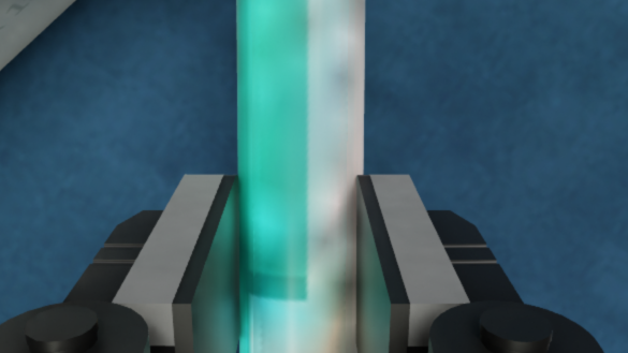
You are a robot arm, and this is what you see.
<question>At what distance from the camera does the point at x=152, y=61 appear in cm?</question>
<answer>Roughly 15.7 centimetres.</answer>
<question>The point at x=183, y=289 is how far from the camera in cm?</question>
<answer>Roughly 6.0 centimetres.</answer>
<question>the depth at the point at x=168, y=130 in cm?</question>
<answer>Roughly 15.9 centimetres.</answer>
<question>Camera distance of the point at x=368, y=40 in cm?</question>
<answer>Roughly 15.7 centimetres.</answer>
